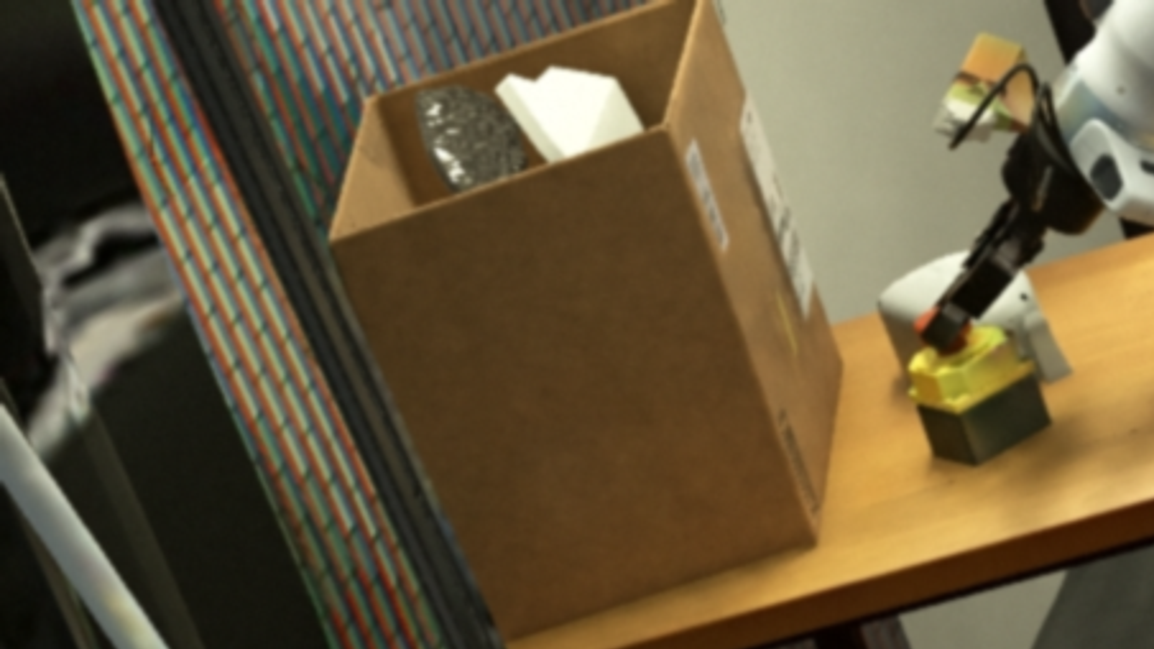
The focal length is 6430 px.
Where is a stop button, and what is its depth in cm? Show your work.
Location: (981, 371)
Endpoints: (919, 414), (1036, 366)
Size in the image = sqrt((1036 - 919)^2 + (414 - 366)^2) = 126 px
Actual size: about 9.2 cm
Distance from the camera = focal length * actual size / size in the image = 6430 * 9.2 / 126 = 469.5 cm
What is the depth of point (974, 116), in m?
4.246
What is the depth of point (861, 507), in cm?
448.4
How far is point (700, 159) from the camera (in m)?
4.420
